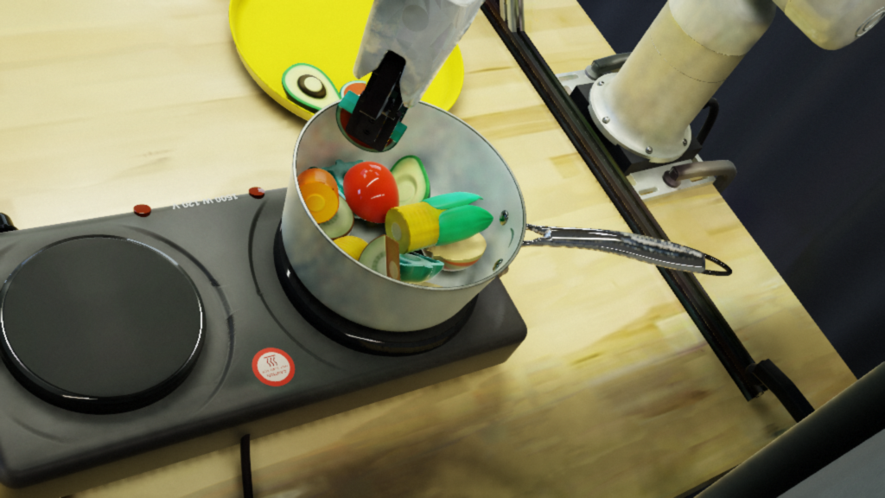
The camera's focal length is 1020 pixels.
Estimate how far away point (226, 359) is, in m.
0.73
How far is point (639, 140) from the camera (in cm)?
108.8
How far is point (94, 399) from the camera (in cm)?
66.1
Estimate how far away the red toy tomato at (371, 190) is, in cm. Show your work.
True size ≈ 5.1 cm
Endpoints: (371, 161), (371, 222)
Apparent size = 222 - 161 = 61 px
Distance from the camera = focal length · true size / apparent size = 1020 · 5.1 / 61 = 85.3 cm
